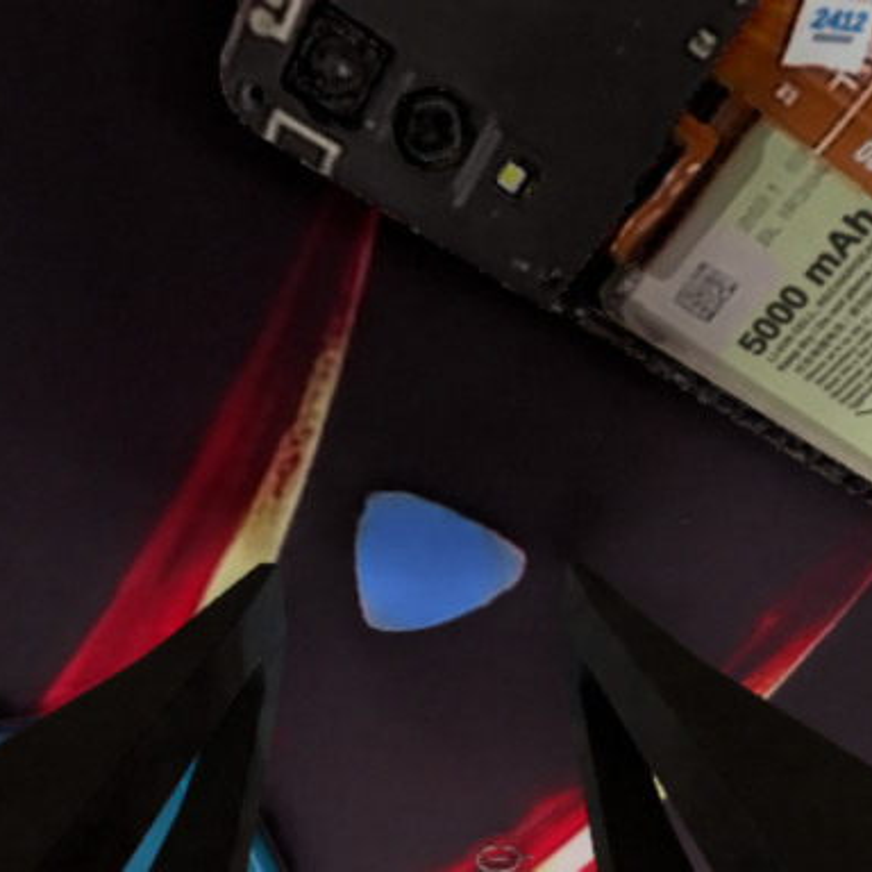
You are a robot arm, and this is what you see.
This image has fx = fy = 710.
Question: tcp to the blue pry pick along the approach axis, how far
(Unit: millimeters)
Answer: 8

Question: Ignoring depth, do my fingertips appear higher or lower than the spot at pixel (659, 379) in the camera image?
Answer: lower

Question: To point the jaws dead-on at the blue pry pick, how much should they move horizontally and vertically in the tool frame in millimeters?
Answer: right 4, up 3

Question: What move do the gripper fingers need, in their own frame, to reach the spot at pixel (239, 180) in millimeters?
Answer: left 24, up 61, forward 10

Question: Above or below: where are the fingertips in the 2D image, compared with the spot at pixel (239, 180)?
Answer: below

